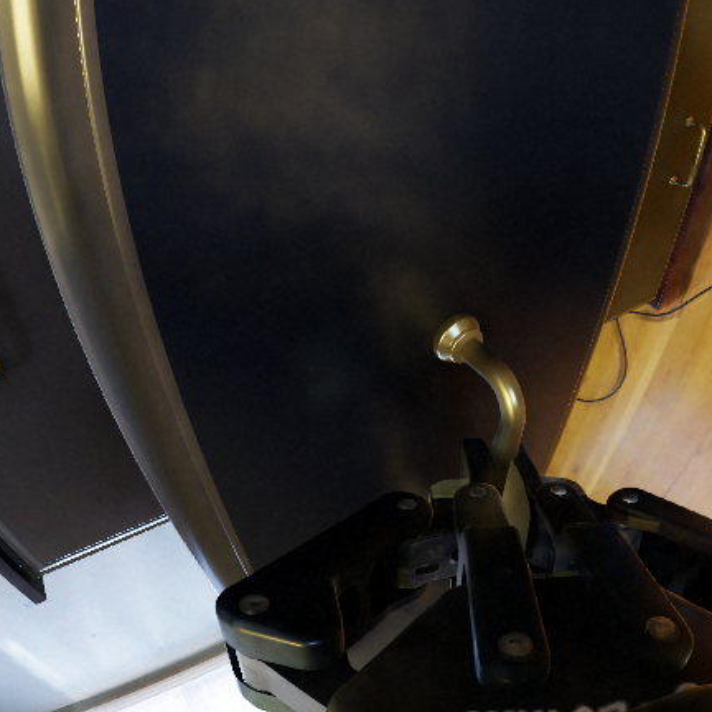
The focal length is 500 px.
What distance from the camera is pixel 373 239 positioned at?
0.114m

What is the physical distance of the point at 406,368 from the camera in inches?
5.79

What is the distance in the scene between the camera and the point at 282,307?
0.368 ft

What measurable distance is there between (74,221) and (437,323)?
100mm

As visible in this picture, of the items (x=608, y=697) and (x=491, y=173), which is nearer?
(x=608, y=697)

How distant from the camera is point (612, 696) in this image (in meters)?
0.055

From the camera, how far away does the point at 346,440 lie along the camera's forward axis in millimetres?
152

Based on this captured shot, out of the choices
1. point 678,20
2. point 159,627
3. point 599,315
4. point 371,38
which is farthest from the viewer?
point 159,627

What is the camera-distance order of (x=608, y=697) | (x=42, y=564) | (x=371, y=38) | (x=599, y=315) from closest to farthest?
(x=608, y=697) → (x=371, y=38) → (x=599, y=315) → (x=42, y=564)

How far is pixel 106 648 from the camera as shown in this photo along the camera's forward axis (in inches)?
54.88

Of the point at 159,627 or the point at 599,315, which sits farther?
the point at 159,627

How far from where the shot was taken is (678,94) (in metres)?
0.495

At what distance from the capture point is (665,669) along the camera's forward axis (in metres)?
0.056

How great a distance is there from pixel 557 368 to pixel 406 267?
0.108 metres

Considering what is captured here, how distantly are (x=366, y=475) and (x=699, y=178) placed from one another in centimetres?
81.4

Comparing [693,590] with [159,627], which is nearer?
[693,590]

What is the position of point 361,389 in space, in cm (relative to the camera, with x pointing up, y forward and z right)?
(-1.0, 14.2, 0.2)

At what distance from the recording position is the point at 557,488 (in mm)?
117

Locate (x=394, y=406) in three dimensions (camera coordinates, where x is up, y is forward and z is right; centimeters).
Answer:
(-1.6, 15.5, 1.2)

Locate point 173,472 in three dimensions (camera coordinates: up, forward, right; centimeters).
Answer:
(-3.0, 12.4, -4.9)

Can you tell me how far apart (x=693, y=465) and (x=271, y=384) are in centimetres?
115.4

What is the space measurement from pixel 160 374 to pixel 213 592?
1.686m

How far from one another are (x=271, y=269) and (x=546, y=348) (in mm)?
123
